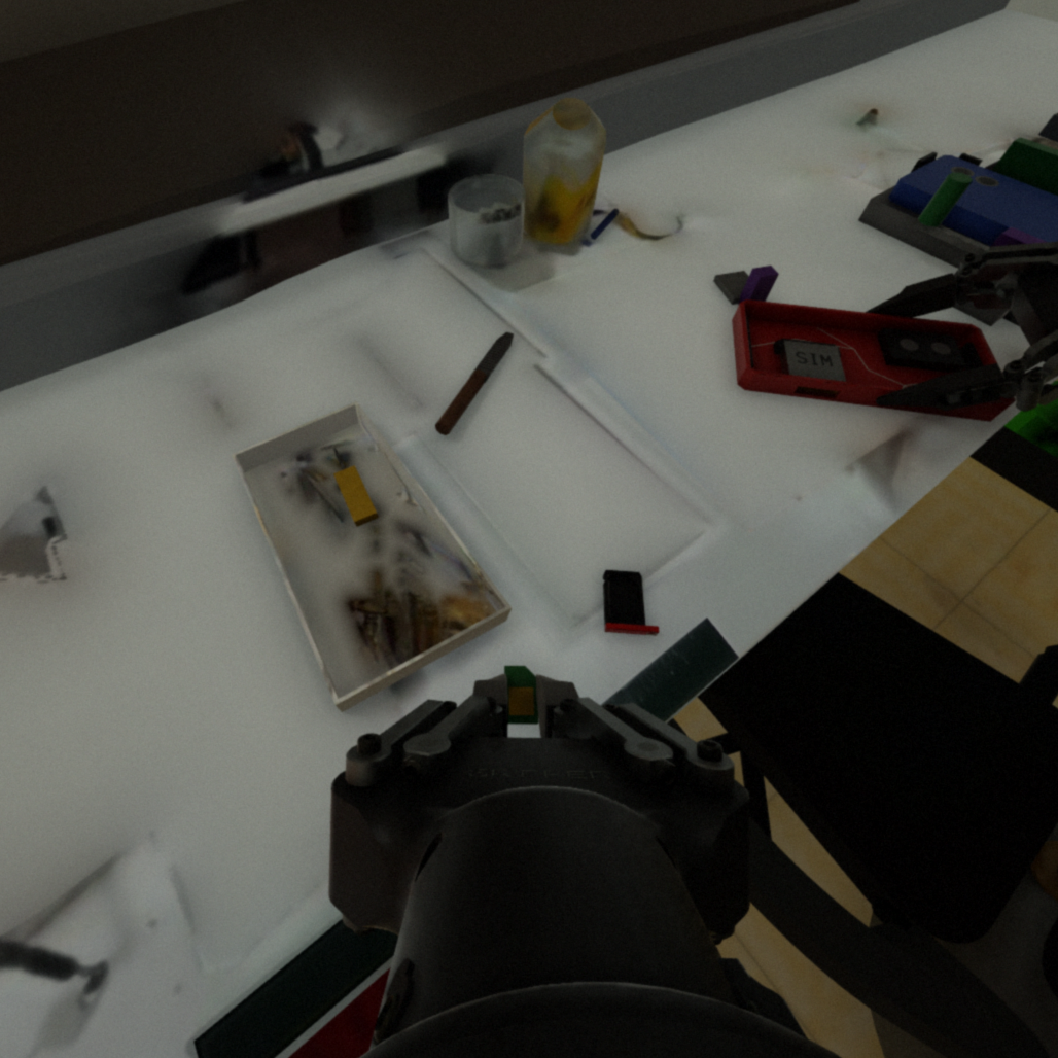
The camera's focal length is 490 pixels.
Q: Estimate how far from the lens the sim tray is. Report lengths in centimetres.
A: About 26.4cm.
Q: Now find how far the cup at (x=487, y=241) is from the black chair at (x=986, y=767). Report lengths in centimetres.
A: About 75.3cm.
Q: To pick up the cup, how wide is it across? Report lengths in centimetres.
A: About 6.4cm.
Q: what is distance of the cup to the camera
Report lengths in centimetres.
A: About 41.5cm.
